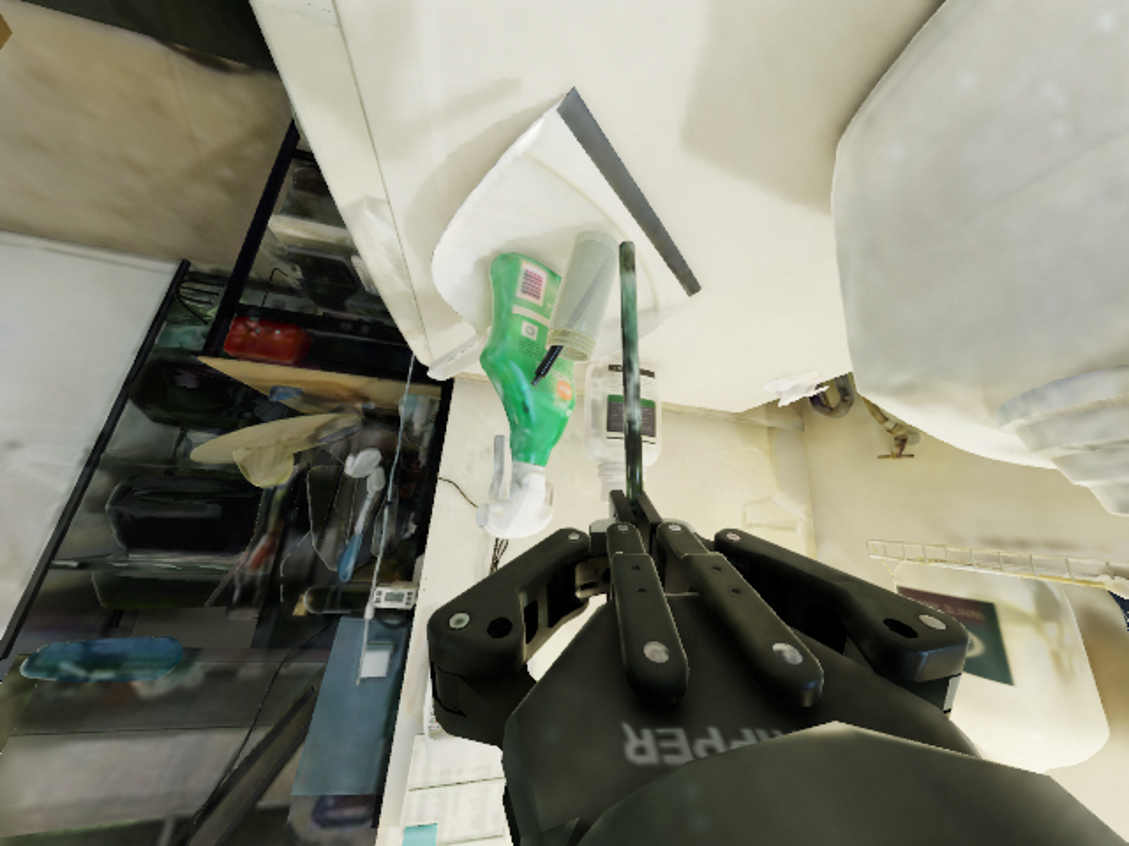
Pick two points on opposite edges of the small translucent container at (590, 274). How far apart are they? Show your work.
Actual span ≈ 4.4 cm
Opposite edges: (559, 288), (608, 302)
Apparent span = sqrt((608 - 559)^2 + (302 - 288)^2) = 51 px
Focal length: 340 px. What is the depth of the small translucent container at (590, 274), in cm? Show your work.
Distance = focal length * actual span / apparent span = 340 * 4.4 / 51 = 29.3 cm
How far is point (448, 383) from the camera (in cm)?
96.7
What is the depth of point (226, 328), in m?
0.886
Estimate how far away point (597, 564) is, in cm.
11.4
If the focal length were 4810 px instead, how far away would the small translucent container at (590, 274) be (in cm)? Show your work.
Distance = focal length * actual span / apparent span = 4810 * 4.4 / 51 = 415.0 cm
